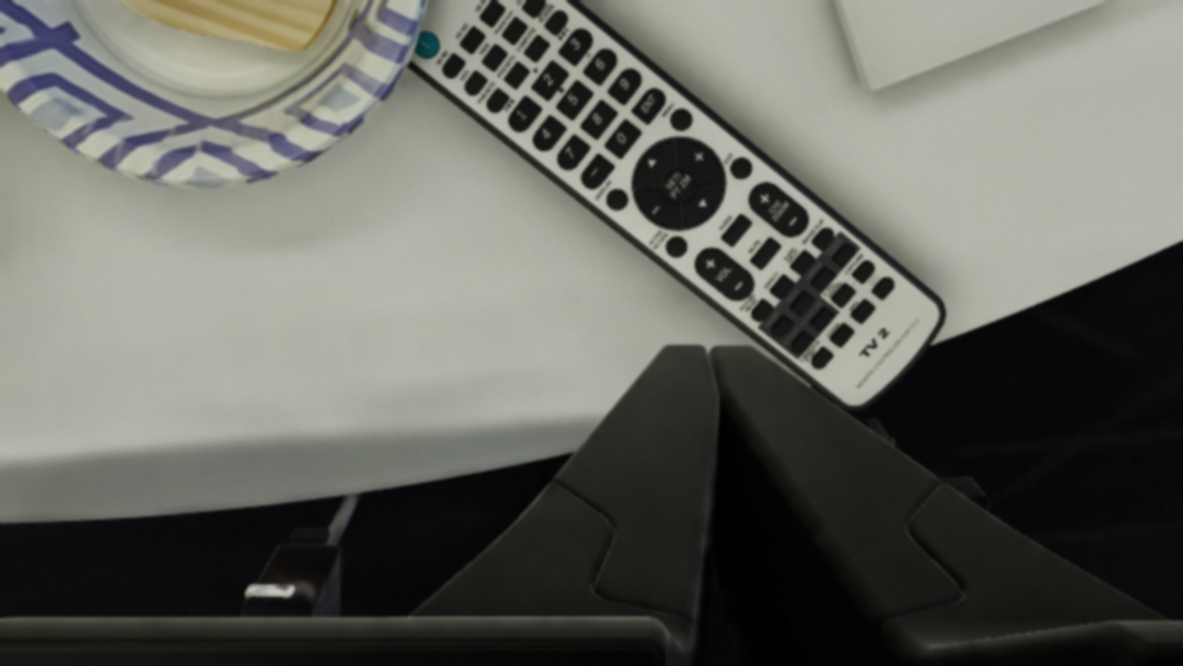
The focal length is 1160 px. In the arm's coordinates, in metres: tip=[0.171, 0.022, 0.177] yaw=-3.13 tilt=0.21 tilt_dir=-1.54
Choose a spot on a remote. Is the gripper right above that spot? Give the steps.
Remote: pixel (855, 299)
Where the gripper would land: (639, 136)
Gap right in the image: about 0.072 m
Gap up in the image: about -0.054 m
Image right, in the arm's axes = (cos(yaw), sin(yaw)) = (cos(-3.13), sin(-3.13)) = (-1.000, -0.012)
Image up, in the arm's axes = (-sin(yaw), cos(yaw)) = (0.012, -1.000)
Move = gap right * image right + gap up * image up = 0.072 * (-1.000, -0.012) + (-0.054) * (0.012, -1.000) = (-0.073, 0.053) m
Target = tip + move = (0.171, 0.022) + (-0.073, 0.053) = (0.098, 0.075) m
Length of the move = sqrt((-0.073)^2 + 0.053^2) = 0.090 m
Lined up (within 0.02 m)? 0.090 >= 0.02, so no
